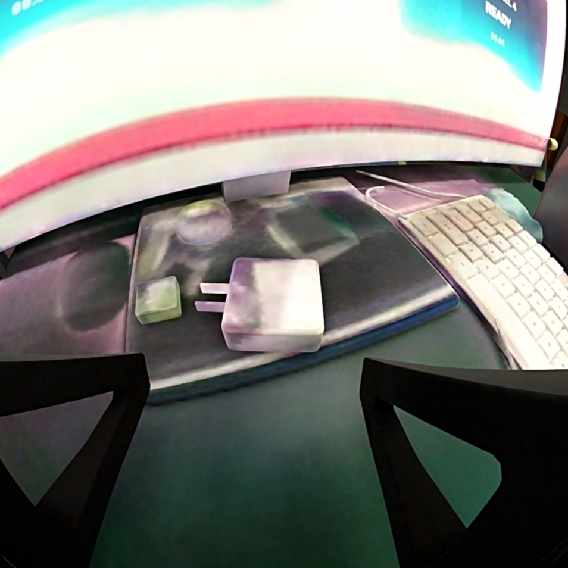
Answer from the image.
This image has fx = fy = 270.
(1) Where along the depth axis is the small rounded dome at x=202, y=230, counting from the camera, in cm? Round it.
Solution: 17 cm
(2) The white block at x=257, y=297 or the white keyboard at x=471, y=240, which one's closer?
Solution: the white block
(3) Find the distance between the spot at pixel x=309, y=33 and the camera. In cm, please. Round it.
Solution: 7 cm
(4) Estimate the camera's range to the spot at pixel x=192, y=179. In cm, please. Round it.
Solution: 9 cm
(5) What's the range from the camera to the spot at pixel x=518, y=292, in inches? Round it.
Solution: 6 in
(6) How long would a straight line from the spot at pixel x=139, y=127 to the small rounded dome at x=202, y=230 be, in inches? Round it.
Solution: 4 in
